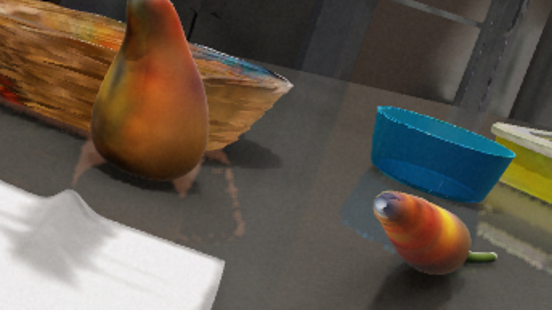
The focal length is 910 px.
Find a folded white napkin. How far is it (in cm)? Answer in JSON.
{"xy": [0, 269], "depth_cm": 32.2}
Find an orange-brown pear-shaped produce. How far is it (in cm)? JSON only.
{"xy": [164, 114], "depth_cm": 48.1}
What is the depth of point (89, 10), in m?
2.59
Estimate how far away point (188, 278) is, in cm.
38.2
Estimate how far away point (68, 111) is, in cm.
56.0
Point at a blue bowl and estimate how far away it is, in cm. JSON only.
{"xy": [419, 155], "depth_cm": 70.6}
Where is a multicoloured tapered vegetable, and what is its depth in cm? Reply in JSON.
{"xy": [438, 244], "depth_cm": 43.7}
